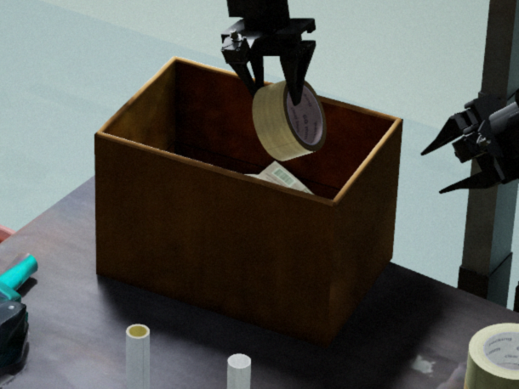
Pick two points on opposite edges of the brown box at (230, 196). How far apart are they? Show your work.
Actual size ≈ 42.6 cm
Edge pixels: (94, 158), (393, 241)
Apparent size = sqrt((393 - 94)^2 + (241 - 158)^2) = 310 px
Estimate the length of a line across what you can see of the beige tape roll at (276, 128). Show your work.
Actual size ≈ 9.5 cm
Edge pixels: (278, 82), (300, 156)
Apparent size = sqrt((300 - 278)^2 + (156 - 82)^2) = 77 px
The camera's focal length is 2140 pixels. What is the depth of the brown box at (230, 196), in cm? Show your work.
Depth = focal length * actual size / apparent size = 2140 * 42.6 / 310 = 294.1 cm
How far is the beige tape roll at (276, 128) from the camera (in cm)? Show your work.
Depth = focal length * actual size / apparent size = 2140 * 9.5 / 77 = 264.0 cm
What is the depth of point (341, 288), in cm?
276.9
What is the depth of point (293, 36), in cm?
257.6
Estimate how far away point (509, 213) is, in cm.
319.3
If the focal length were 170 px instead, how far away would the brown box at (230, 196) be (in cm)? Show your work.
Depth = focal length * actual size / apparent size = 170 * 42.6 / 310 = 23.4 cm
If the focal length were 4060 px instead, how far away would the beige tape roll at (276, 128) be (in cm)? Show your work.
Depth = focal length * actual size / apparent size = 4060 * 9.5 / 77 = 500.9 cm
